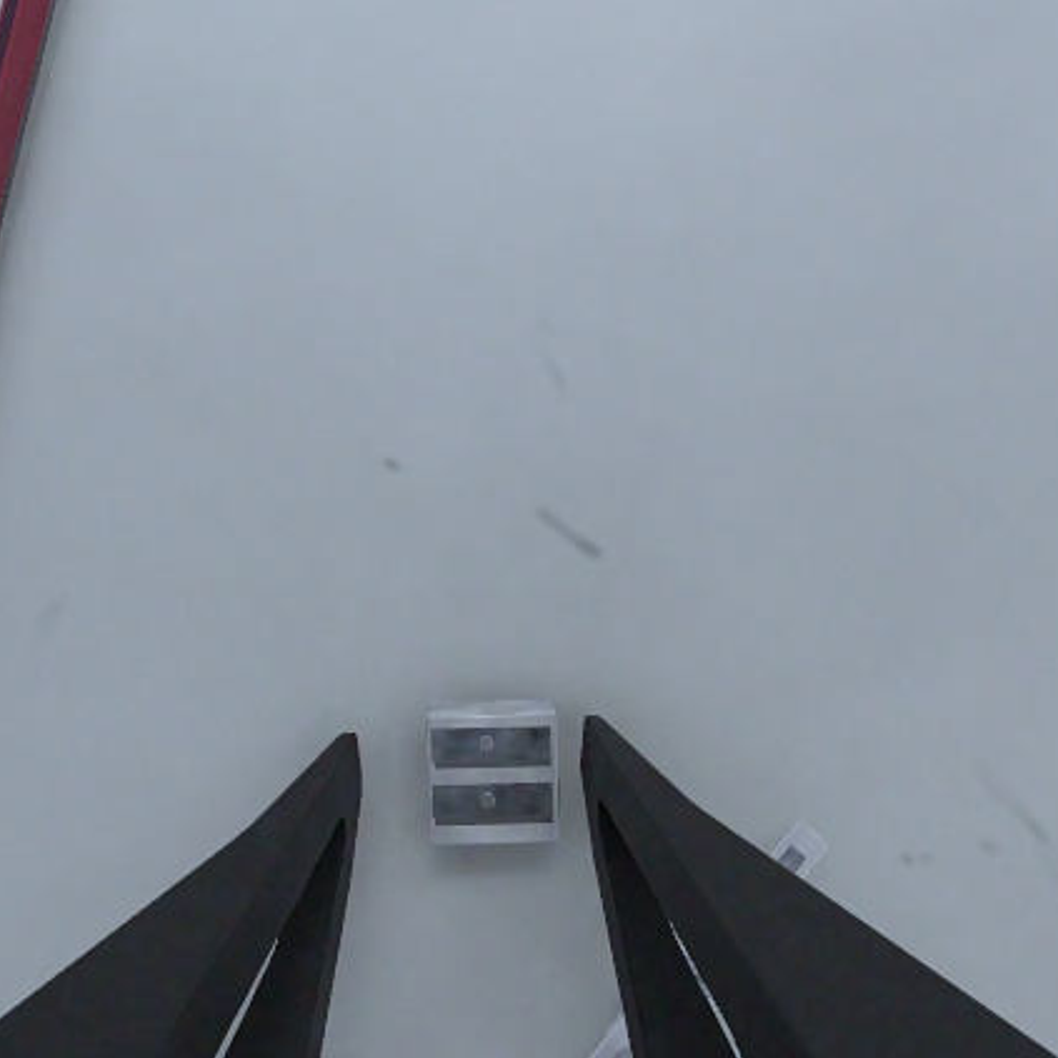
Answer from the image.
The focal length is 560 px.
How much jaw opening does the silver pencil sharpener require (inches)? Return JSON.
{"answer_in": 1.0}
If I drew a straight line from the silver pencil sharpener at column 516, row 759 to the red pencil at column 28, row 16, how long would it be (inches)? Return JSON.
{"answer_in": 7.5}
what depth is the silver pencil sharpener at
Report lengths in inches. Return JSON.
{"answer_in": 4.2}
